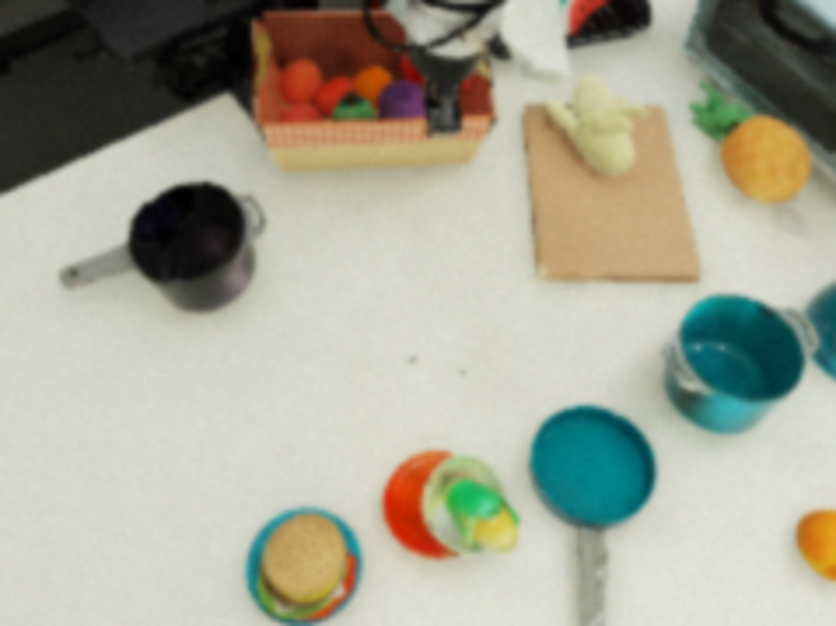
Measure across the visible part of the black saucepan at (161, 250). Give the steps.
Real size ≈ 11.1 cm
Edges: (154, 290), (175, 185)
Size in the image = √((175 - 154)² + (290 - 185)²) = 107 px
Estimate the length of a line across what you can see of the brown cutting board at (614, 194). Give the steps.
Real size ≈ 17.7 cm
Edges: (529, 194), (684, 194)
Size in the image = 684 - 529 = 155 px
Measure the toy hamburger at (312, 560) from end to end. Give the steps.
Real size ≈ 8.9 cm
Edges: (266, 608), (342, 531)
Size in the image = √((342 - 266)² + (608 - 531)²) = 108 px
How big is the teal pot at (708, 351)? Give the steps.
Real size ≈ 13.9 cm
Edges: (679, 412), (782, 308)
Size in the image = √((782 - 679)² + (412 - 308)²) = 146 px
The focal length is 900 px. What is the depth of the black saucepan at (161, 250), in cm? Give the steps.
Depth = focal length · real size / size in the image = 900 · 11.1 / 107 = 93.4 cm
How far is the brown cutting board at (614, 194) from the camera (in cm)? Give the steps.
Depth = focal length · real size / size in the image = 900 · 17.7 / 155 = 102.8 cm
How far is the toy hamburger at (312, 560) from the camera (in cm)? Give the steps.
Depth = focal length · real size / size in the image = 900 · 8.9 / 108 = 74.2 cm
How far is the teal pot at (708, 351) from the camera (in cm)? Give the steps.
Depth = focal length · real size / size in the image = 900 · 13.9 / 146 = 85.7 cm
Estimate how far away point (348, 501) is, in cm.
81.6
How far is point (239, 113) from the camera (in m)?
1.097
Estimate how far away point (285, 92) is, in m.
1.068
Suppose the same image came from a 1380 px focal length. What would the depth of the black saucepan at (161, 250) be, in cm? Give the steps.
Depth = focal length · real size / size in the image = 1380 · 11.1 / 107 = 143.2 cm
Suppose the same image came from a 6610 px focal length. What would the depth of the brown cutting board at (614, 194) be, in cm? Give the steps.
Depth = focal length · real size / size in the image = 6610 · 17.7 / 155 = 754.8 cm
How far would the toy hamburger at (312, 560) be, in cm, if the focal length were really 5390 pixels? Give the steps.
Depth = focal length · real size / size in the image = 5390 · 8.9 / 108 = 444.2 cm
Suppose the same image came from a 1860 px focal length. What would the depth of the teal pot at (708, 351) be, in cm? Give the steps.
Depth = focal length · real size / size in the image = 1860 · 13.9 / 146 = 177.1 cm
